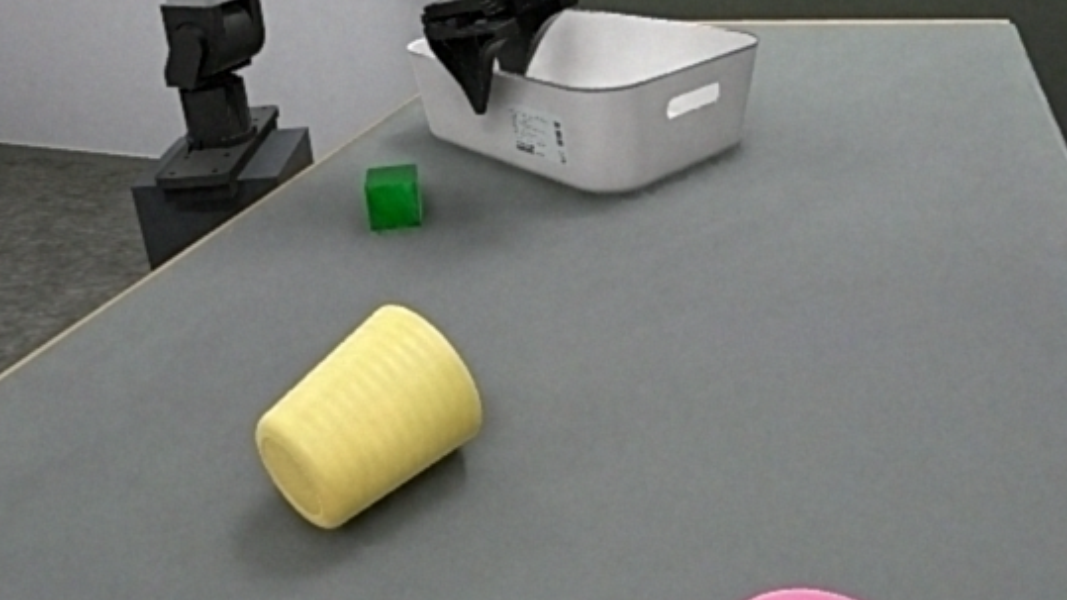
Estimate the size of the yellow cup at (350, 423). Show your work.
Physical size: about 10.1 cm
Edge pixels: (271, 476), (457, 352)
Apparent size = sqrt((457 - 271)^2 + (476 - 352)^2) = 224 px
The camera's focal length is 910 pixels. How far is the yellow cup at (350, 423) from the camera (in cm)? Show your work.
Depth = focal length * physical size / apparent size = 910 * 10.1 / 224 = 41.0 cm
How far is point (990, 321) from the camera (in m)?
0.507
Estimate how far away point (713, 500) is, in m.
0.401
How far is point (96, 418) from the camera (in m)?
0.504
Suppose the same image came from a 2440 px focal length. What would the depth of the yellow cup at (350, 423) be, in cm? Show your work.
Depth = focal length * physical size / apparent size = 2440 * 10.1 / 224 = 110.0 cm
